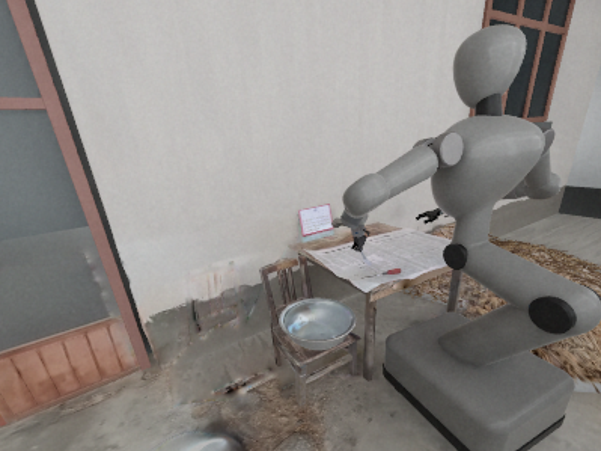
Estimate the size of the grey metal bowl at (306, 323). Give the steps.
Real span ≈ 35.2 cm
Opposite edges: (280, 324), (355, 324)
Span in the image = 355 - 280 = 75 px
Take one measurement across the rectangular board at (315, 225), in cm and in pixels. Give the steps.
Real span ≈ 20.6 cm
Opposite edges: (312, 206), (318, 238)
Span in the image = √((318 - 312)² + (238 - 206)²) = 33 px
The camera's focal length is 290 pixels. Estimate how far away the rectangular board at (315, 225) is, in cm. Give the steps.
Distance from the camera = focal length · real span / span in the image = 290 · 20.6 / 33 = 181.0 cm
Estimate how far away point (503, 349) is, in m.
1.018
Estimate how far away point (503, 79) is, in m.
0.873
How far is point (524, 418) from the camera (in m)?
0.962
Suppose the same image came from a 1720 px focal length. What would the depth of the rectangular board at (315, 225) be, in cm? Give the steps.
Distance from the camera = focal length · real span / span in the image = 1720 · 20.6 / 33 = 1073.7 cm
